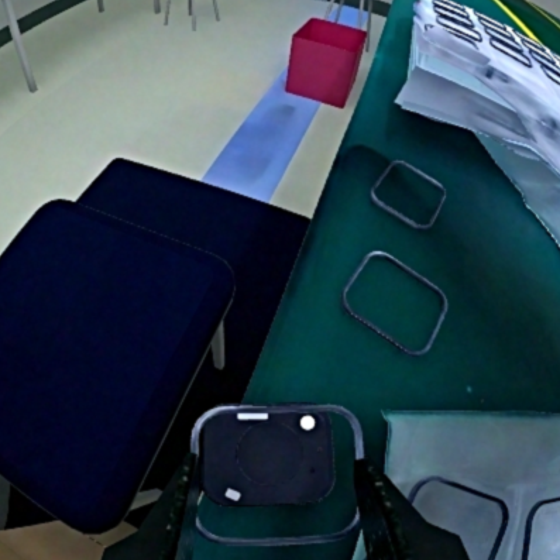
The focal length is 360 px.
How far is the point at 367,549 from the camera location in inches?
2.56

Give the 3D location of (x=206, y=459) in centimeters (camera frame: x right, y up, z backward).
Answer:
(-2.1, -5.4, -9.8)

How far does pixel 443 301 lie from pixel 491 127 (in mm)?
156

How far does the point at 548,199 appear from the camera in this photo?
0.659 ft

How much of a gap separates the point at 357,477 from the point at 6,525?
0.914 m

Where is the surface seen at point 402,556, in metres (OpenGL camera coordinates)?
(0.023, -0.050, -0.049)

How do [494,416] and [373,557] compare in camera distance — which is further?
[494,416]

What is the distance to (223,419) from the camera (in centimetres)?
10.4

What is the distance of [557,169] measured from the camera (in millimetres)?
208

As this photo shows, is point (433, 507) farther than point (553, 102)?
No

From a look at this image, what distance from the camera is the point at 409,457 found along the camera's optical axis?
9.8 centimetres

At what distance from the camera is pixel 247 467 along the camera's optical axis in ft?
0.319

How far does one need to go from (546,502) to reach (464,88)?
10.23 inches

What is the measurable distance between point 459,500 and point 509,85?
0.833 feet

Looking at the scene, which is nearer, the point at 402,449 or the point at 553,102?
the point at 402,449

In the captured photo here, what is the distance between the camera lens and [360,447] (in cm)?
8.3

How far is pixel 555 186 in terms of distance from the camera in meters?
0.212
